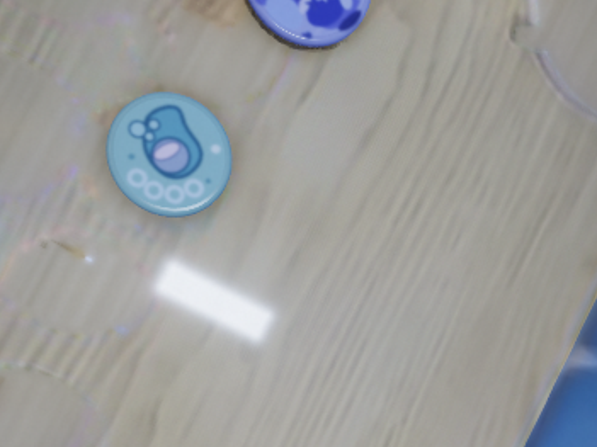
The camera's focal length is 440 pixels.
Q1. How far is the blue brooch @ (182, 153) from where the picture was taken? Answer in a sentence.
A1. From the viewpoint of this photo, the blue brooch @ (182, 153) is 19 cm away.

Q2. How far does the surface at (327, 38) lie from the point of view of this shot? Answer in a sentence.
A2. The distance from the camera to the surface at (327, 38) comes out to 21 cm.

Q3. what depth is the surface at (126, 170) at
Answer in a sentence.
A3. The distance from the camera to the surface at (126, 170) is 18 cm.

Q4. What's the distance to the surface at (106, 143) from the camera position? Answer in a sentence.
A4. Looking through the camera, the surface at (106, 143) is about 19 cm away.

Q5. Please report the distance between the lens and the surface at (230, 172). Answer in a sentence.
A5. The surface at (230, 172) has a depth from the camera of 20 cm.

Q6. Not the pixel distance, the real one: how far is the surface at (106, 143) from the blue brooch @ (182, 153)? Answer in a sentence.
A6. The Euclidean distance from the surface at (106, 143) to the blue brooch @ (182, 153) measures 3 cm.

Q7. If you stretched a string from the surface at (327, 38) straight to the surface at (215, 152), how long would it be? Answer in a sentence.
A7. The straight-line distance between the surface at (327, 38) and the surface at (215, 152) is 7 cm.

